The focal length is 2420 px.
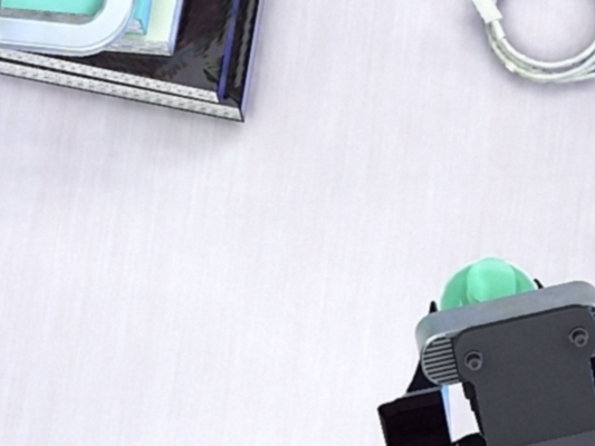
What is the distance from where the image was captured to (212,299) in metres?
1.283

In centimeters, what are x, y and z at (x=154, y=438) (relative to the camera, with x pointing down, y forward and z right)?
(11.3, 126.6, -7.5)

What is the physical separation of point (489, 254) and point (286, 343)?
11.7 cm

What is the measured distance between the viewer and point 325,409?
1265 millimetres

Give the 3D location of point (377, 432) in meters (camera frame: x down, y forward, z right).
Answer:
(0.109, 1.260, 0.042)

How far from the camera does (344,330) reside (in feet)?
4.183

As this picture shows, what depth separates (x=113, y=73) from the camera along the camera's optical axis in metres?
1.275

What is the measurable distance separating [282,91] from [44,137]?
13.2 centimetres

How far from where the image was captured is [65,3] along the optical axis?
122.7cm

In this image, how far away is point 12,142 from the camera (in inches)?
51.62

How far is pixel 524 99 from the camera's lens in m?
1.301

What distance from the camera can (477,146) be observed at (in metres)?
1.296

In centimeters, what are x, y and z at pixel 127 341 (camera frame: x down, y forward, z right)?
(6.3, 128.0, -9.0)

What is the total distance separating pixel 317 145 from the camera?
130.1cm

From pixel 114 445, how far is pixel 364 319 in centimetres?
14.7
